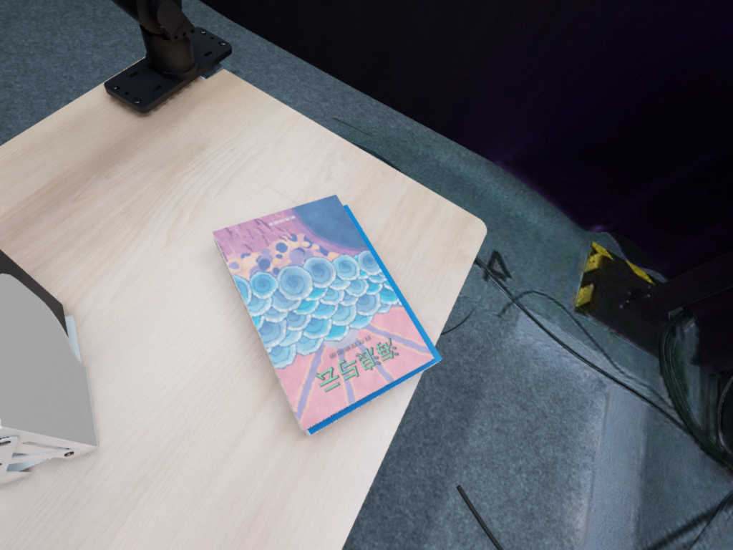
Need depth of pixel 268,419 from the camera.
Options: 80 centimeters | 42 centimeters
42 centimeters
distance from camera to pixel 539,545?
Options: 395 centimeters | 204 centimeters | 105 centimeters
105 centimeters
Compute the depth of pixel 284,55 in camera coordinates.
Options: 78 centimeters | 36 centimeters | 168 centimeters
168 centimeters
